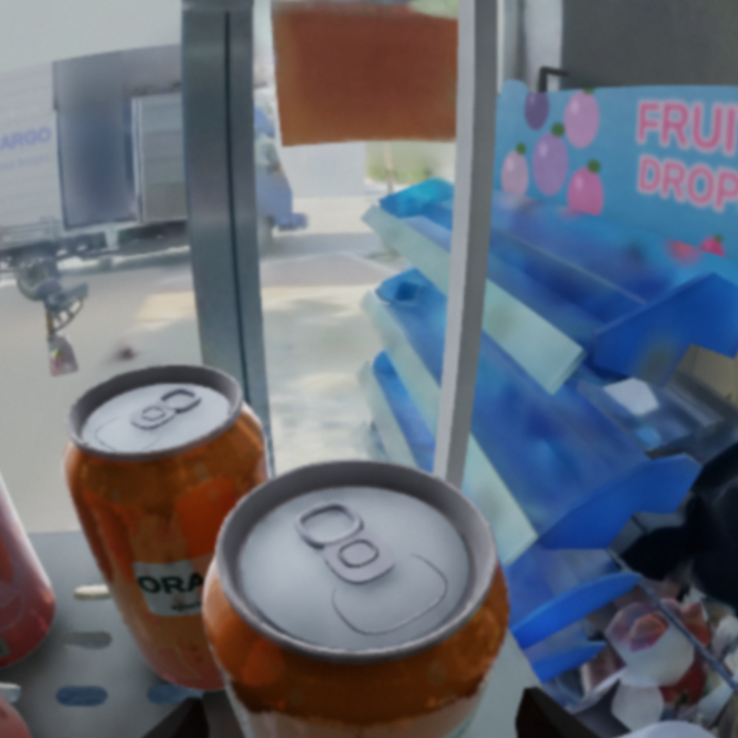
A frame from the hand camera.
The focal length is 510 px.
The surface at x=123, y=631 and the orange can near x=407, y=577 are 6.4 in apart.
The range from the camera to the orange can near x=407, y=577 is 3.5 in.
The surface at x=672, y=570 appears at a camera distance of 20.3 in.
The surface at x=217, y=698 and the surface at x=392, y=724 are 5.0 in apart.
